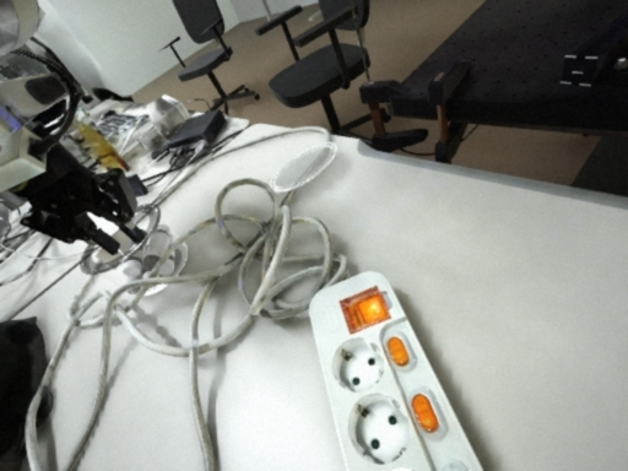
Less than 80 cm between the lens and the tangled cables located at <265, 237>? Yes
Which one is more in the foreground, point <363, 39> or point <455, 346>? Point <455, 346>
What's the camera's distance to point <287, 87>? 149.9 cm
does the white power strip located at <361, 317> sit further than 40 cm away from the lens No
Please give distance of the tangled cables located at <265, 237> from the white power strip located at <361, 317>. 16.6 cm
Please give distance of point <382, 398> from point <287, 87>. 153.6 cm
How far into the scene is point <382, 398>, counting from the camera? 21.7 cm
